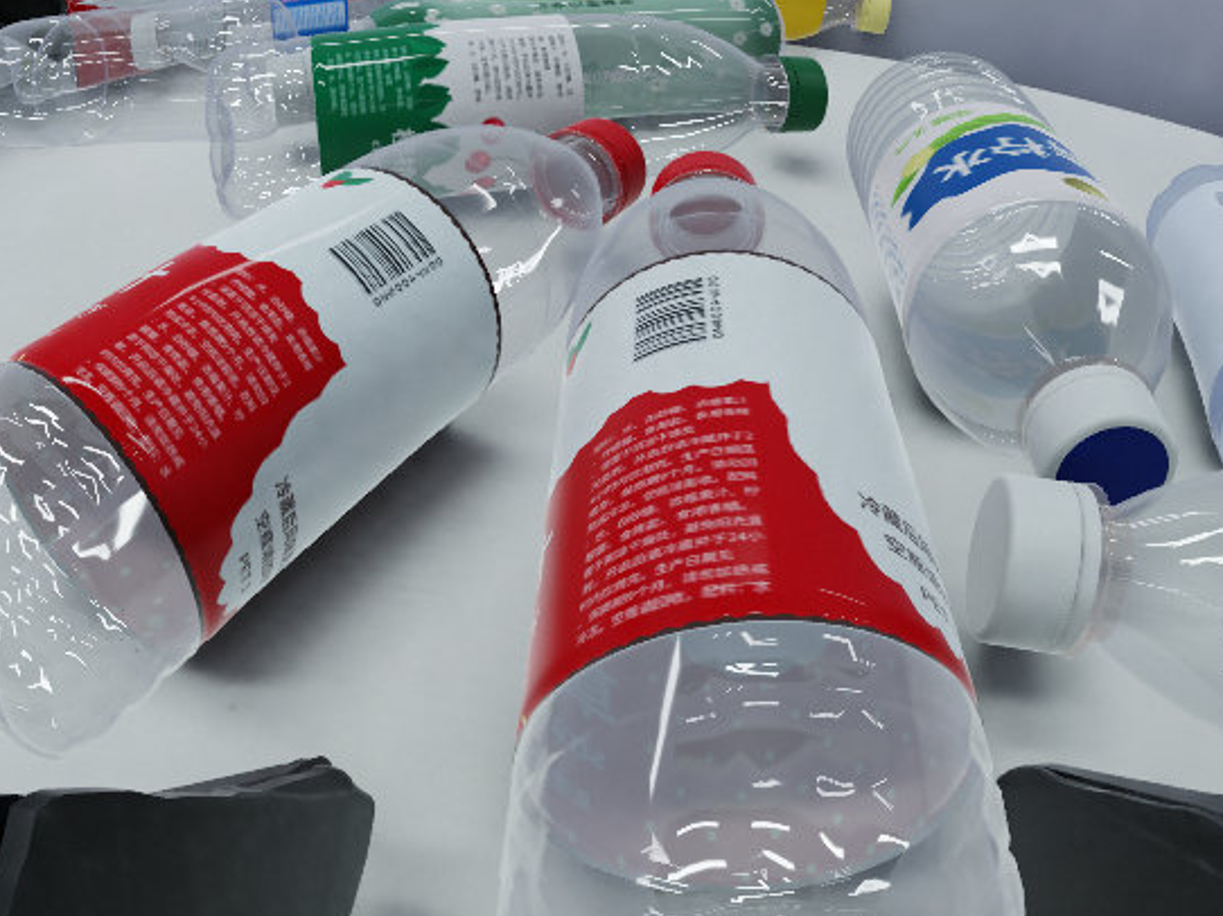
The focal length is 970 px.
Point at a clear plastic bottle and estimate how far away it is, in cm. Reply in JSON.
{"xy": [100, 71], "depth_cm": 32.9}
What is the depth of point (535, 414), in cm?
23.8
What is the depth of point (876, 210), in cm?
26.3
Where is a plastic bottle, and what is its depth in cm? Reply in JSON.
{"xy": [682, 736], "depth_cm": 9.5}
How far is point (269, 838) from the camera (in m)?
0.094
